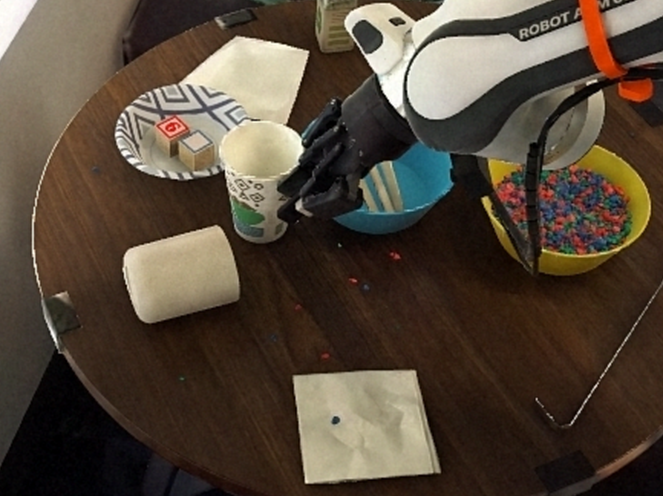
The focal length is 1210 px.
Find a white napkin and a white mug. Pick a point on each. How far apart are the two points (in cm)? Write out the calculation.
White napkin: pixel (389, 406), depth ~ 116.8 cm
White mug: pixel (199, 268), depth ~ 120.4 cm
Gap in the image plane ~ 22.7 cm
Depth gap = 120.4 - 116.8 = 3.6 cm
Straight-line distance = sqrt(gap in the image plane**2 + depth gap**2) = sqrt(22.7**2 + 3.6**2) = 23.0 cm
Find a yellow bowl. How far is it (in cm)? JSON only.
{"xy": [633, 181], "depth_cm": 128.9}
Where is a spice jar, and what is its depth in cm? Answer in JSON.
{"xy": [339, 11], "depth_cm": 148.4}
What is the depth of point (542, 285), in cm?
127.5
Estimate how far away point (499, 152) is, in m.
0.929
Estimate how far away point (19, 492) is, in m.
2.313
